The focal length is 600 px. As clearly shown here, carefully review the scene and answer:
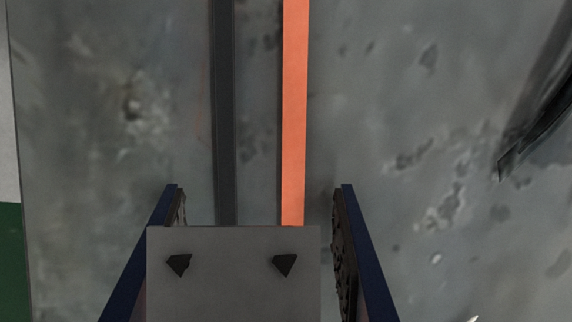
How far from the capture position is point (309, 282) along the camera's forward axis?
0.306ft

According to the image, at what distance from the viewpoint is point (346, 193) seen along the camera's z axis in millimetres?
196

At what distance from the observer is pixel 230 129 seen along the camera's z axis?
0.20m

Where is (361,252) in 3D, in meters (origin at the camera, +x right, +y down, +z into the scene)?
(0.021, 0.025, 0.164)

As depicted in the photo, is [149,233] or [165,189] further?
[165,189]

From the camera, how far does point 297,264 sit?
93 millimetres

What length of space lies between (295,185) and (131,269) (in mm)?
72

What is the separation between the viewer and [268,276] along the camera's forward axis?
0.306 ft

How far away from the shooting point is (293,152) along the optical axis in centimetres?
20.5

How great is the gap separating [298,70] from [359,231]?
56mm

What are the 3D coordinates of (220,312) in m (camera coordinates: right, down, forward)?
(-0.010, 0.023, 0.093)

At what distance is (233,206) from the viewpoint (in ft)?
0.70

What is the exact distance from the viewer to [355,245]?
16.7 cm

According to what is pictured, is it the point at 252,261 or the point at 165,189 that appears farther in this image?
the point at 165,189

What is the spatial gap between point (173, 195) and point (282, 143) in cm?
4.0

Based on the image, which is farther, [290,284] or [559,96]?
[559,96]
